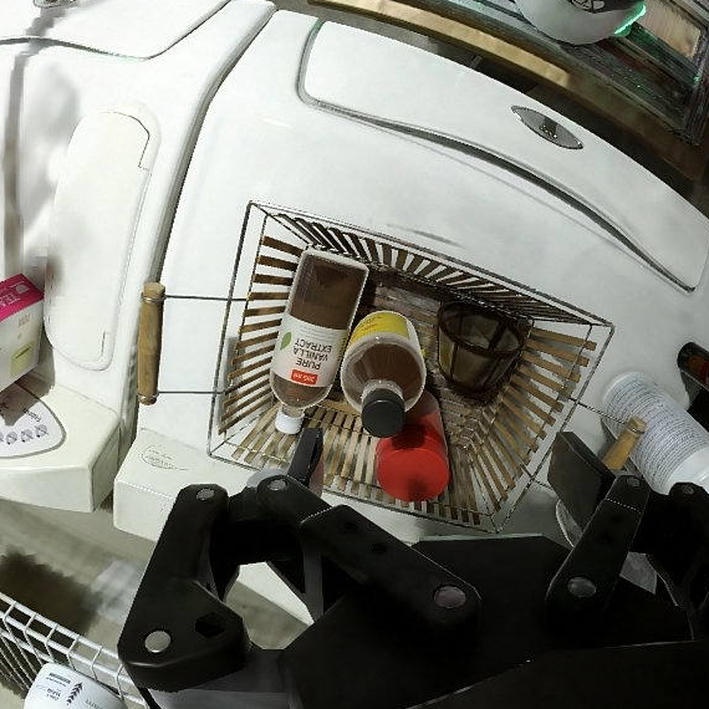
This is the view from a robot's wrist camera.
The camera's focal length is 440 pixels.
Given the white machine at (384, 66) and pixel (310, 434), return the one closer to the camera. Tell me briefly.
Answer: Pixel (310, 434).
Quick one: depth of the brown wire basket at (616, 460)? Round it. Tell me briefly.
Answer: That's 14 inches.
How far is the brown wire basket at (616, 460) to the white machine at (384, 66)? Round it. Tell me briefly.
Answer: Straight line: 18 inches.
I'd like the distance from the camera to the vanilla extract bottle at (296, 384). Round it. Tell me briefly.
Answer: Looks like 16 inches.
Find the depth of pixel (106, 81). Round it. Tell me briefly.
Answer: 14 inches.
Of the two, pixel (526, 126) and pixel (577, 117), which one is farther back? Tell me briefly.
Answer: Looks like pixel (577, 117).
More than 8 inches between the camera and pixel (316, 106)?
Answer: Yes.
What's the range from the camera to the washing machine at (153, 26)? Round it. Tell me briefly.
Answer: It's 15 inches away.
